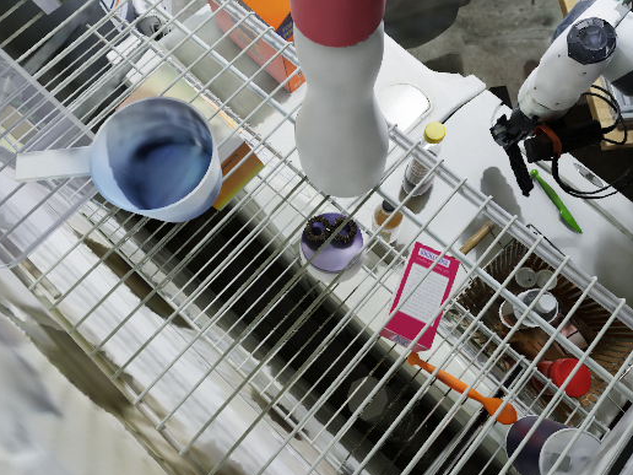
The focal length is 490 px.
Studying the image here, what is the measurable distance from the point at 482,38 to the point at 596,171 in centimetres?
81.3

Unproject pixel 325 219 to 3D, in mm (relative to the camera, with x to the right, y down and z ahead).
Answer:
(13, -27, 688)

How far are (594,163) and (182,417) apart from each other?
211.7 cm

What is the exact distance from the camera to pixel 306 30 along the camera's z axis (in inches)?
8.70

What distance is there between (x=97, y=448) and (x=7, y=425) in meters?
0.065

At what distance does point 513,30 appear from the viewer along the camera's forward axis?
88.47 inches

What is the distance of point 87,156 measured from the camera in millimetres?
359

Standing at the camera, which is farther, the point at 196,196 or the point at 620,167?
the point at 620,167

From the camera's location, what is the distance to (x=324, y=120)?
11.90 inches

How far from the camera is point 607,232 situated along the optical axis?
1.068m

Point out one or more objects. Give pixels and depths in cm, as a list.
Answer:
- white bottle (345, 77): 24.6 cm
- blue container (124, 165): 39.5 cm

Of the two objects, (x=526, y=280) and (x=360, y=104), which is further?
(x=526, y=280)

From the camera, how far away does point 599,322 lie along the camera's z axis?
1.019 metres

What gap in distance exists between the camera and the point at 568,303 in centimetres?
101.8

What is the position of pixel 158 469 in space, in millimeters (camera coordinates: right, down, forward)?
(-112, 165, 361)

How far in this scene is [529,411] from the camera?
70.3 cm

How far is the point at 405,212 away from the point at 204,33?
1075 mm

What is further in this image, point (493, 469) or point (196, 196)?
point (493, 469)
